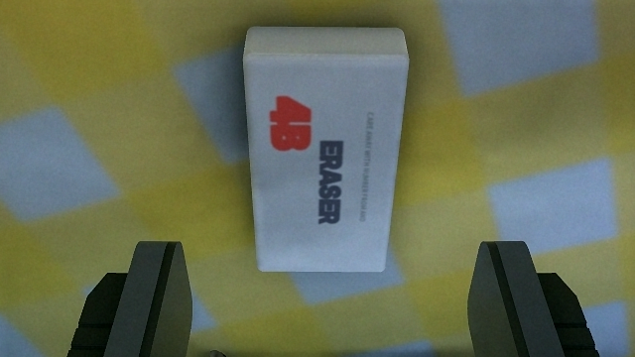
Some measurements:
The small white block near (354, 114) sideways from the fingers: how far (millimeters)? Use signs: + is right. -> 5
My fingers vs pixel (236, 101): how far apart, left to right (millimeters)? Use signs: + is right. -> -20
gripper pushed 40 millimetres where it points... still short of pixel (347, 107)? -> No
aim check on pixel (394, 221), tolerance 50 millimetres -> Yes
